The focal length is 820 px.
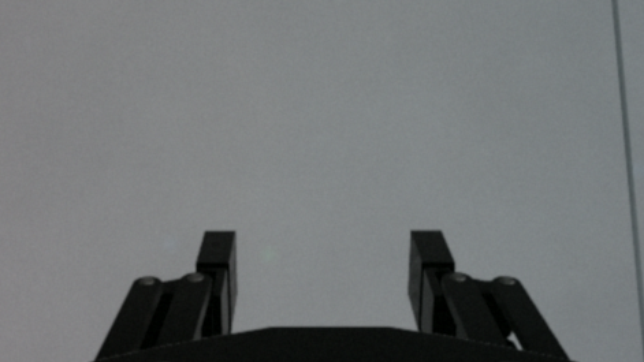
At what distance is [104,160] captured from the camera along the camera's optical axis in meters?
0.446

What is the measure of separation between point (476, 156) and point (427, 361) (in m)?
0.363

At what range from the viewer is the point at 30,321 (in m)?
0.435

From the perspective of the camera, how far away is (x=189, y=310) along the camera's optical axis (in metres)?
0.166

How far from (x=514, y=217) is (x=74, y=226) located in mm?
258

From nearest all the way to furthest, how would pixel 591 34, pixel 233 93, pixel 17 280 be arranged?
pixel 17 280 → pixel 233 93 → pixel 591 34

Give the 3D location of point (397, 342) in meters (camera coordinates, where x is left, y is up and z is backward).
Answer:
(-0.014, -0.029, -0.150)

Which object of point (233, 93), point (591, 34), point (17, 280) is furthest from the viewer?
point (591, 34)

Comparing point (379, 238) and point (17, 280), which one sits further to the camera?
point (379, 238)

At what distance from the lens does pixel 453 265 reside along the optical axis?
0.189m

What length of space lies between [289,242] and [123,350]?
31.8 centimetres

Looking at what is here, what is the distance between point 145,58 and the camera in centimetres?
45.3

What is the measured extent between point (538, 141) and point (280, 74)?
0.540 ft

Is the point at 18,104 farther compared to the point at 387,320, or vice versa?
the point at 387,320

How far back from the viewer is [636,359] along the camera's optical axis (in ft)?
1.693

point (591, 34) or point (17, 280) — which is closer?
point (17, 280)

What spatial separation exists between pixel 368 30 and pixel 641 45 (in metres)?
0.181

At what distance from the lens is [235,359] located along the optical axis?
0.144 meters

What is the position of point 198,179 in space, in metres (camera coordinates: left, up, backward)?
(0.069, 0.001, -0.458)

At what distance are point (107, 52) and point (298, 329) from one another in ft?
1.087

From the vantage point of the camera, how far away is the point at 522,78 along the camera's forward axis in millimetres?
505

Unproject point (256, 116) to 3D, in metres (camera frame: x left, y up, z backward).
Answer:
(0.038, 0.037, -0.466)

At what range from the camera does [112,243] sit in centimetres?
44.6
